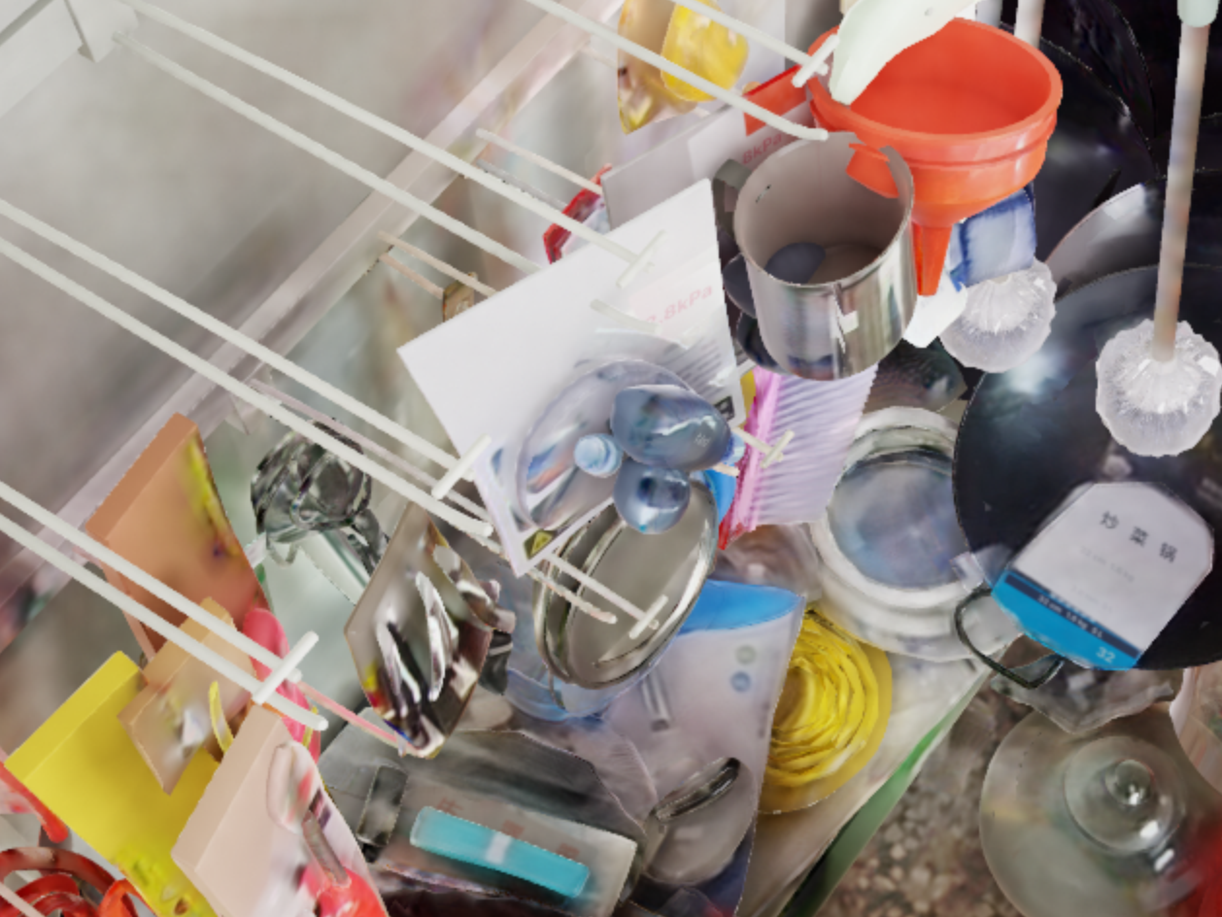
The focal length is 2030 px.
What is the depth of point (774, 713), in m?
1.63
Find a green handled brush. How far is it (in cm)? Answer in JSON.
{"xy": [1170, 391], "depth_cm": 139.5}
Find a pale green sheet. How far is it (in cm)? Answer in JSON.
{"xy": [898, 18], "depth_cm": 88.9}
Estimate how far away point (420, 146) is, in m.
0.81
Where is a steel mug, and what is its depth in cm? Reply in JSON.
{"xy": [834, 339], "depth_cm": 89.8}
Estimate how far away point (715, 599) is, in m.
1.59
